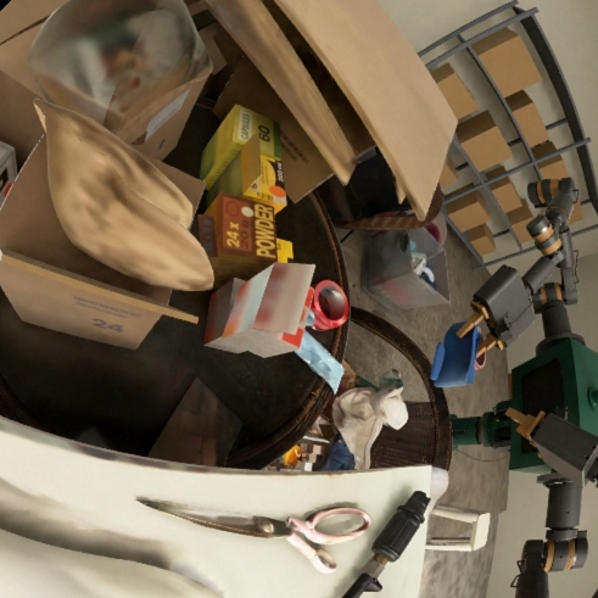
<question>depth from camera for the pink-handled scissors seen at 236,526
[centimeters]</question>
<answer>19.9 cm</answer>
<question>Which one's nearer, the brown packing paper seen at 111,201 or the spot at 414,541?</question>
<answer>the brown packing paper seen at 111,201</answer>
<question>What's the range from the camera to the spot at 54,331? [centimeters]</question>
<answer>34.0 cm</answer>
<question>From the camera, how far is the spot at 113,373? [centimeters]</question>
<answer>38.3 cm</answer>
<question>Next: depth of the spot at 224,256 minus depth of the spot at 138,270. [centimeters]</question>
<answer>18.4 cm</answer>
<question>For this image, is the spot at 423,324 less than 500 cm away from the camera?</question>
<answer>yes</answer>
